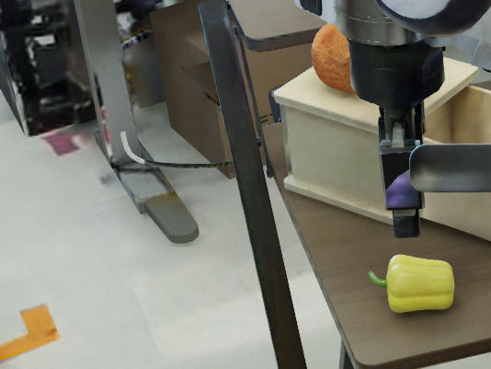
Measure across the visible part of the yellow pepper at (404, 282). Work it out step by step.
Real span ≈ 6.8 cm
Opposite edges: (377, 285), (454, 279)
Span in the image = sqrt((454 - 377)^2 + (285 - 279)^2) = 77 px
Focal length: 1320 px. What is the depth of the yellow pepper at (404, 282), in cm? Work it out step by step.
Distance from the camera = focal length * real span / span in the image = 1320 * 6.8 / 77 = 116.6 cm
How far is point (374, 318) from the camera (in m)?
1.165
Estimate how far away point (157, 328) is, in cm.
238.0
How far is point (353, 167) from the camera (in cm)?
128.6
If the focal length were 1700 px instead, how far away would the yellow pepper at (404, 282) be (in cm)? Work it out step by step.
Distance from the camera = focal length * real span / span in the image = 1700 * 6.8 / 77 = 150.1 cm
